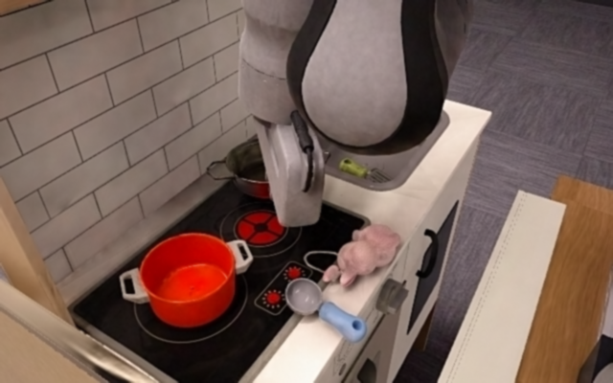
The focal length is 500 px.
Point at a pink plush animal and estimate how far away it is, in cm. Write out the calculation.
Pixel: (370, 255)
Opposite edges: (321, 272), (399, 235)
Size in pixels = √((399 - 321)² + (272 - 235)²) = 86 px
True size ≈ 8.7 cm
Depth = focal length · true size / size in pixels = 500 · 8.7 / 86 = 50.6 cm
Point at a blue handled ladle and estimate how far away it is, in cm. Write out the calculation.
Pixel: (299, 290)
Opposite edges: (288, 284), (361, 340)
Size in pixels = √((361 - 288)² + (340 - 284)²) = 92 px
True size ≈ 8.4 cm
Depth = focal length · true size / size in pixels = 500 · 8.4 / 92 = 45.7 cm
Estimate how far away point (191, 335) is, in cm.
44.5
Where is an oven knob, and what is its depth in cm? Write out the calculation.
Pixel: (394, 301)
Opposite edges: (384, 313), (399, 282)
Size in pixels = √((399 - 384)² + (313 - 282)²) = 34 px
True size ≈ 3.8 cm
Depth = focal length · true size / size in pixels = 500 · 3.8 / 34 = 55.9 cm
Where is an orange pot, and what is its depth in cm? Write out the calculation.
Pixel: (179, 277)
Opposite edges: (148, 252), (233, 296)
Size in pixels = √((233 - 148)² + (296 - 252)²) = 96 px
True size ≈ 8.9 cm
Depth = focal length · true size / size in pixels = 500 · 8.9 / 96 = 46.4 cm
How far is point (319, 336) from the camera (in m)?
0.45
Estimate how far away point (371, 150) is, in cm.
30.9
